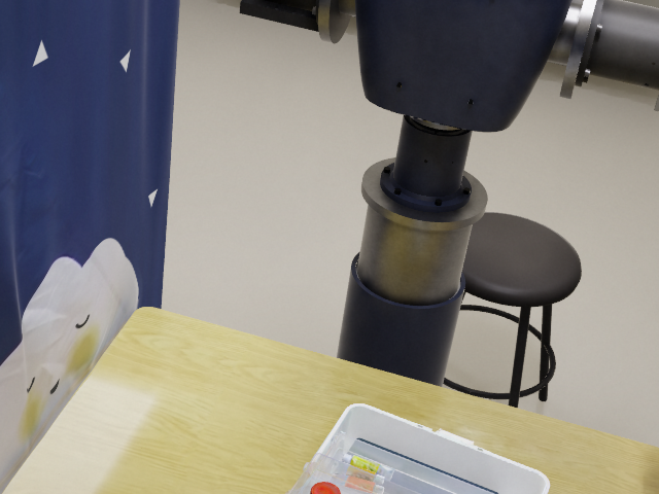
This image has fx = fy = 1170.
- the surface at [476, 97] z-depth: 1.53 meters
- the surface at [288, 222] depth estimate: 3.36 meters
- the surface at [288, 266] depth value: 3.17 meters
- lens-to-surface at [330, 250] distance: 3.26 meters
- the surface at [595, 474] depth from viewpoint: 1.55 meters
- the surface at [362, 29]/the surface at [226, 227] farther from lens: the surface at [226, 227]
